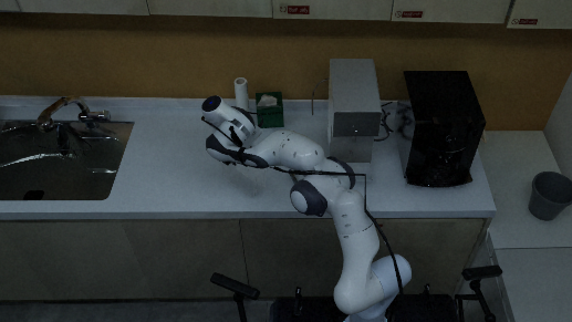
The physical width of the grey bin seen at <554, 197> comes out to 0.7 feet.
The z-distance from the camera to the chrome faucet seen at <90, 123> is 7.4 feet.
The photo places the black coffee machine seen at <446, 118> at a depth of 6.3 feet.
